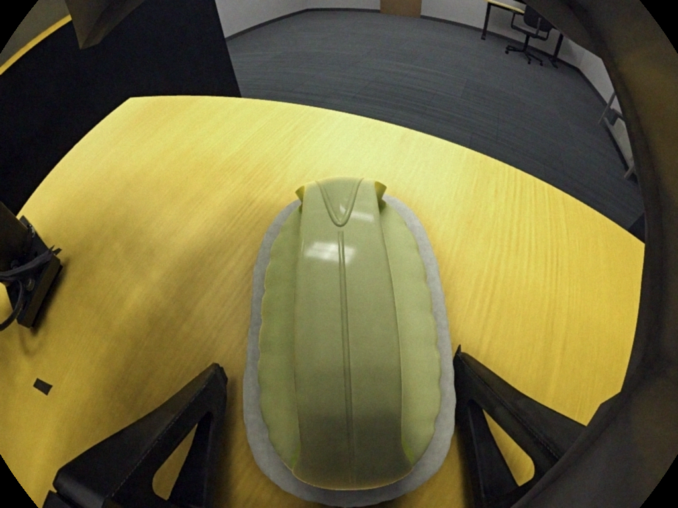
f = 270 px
<question>Please report the distance between the lens and the surface at (491,373). No need to be exact. Tell me briefly.</question>
<answer>0.08 m or so.</answer>
<question>Find the distance between the surface at (324,241) and the camera. No need to be exact. Tell me briefly.</question>
<answer>Depth: 0.06 m.</answer>
<question>Let me know the depth of the surface at (232,245). No need to be exact. Tell me briefly.</question>
<answer>Somewhere near 0.14 m.</answer>
<question>What is the distance between the camera and the surface at (193,151)? No need to be exact. Tell me briefly.</question>
<answer>Looks like 0.20 m.</answer>
